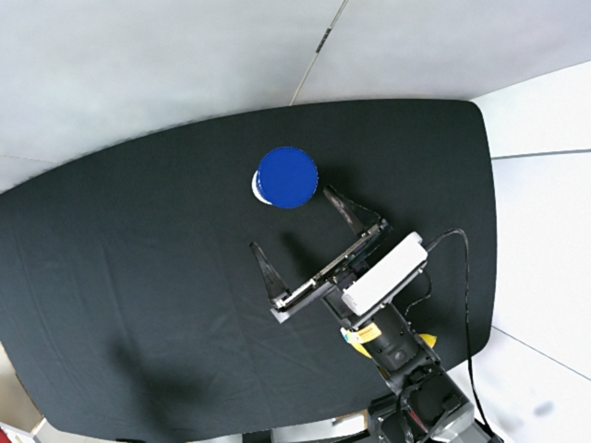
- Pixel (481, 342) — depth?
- 19.6 inches
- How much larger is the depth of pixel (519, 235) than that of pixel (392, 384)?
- 6.7 inches
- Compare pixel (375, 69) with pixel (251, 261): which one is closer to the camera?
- pixel (375, 69)
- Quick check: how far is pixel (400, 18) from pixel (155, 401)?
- 26.0 inches
